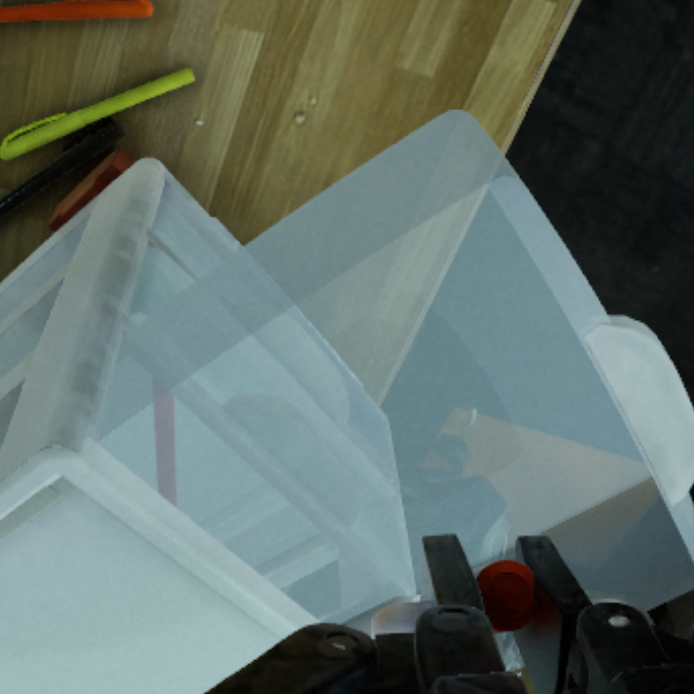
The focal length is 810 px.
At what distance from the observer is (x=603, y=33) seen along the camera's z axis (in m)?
1.22

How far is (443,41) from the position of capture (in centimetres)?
49.0

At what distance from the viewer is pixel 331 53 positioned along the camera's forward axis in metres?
0.49

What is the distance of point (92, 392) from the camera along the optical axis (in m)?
0.29

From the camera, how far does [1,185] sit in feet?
1.69

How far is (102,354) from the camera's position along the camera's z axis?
309 millimetres

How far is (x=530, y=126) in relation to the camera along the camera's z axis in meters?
1.32

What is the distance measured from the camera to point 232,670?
0.35 m

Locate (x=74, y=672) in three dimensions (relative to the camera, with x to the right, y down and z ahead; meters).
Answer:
(-0.129, 0.150, 0.343)

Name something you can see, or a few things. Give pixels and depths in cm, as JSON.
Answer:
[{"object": "black marker", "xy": [39, 181], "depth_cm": 50.6}]

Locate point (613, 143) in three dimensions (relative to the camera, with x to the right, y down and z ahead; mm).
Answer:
(457, -366, 1339)
